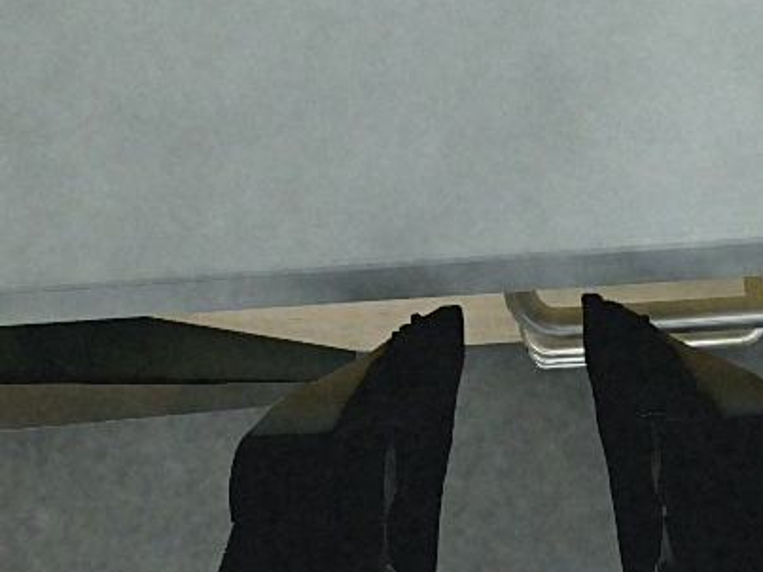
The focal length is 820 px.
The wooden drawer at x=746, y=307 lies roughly five centimetres from the fingertips.
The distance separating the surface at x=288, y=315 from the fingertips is twenty-five centimetres.
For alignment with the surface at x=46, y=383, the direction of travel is left.
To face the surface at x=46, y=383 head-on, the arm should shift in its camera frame down.
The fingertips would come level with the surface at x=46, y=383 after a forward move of eleven centimetres.
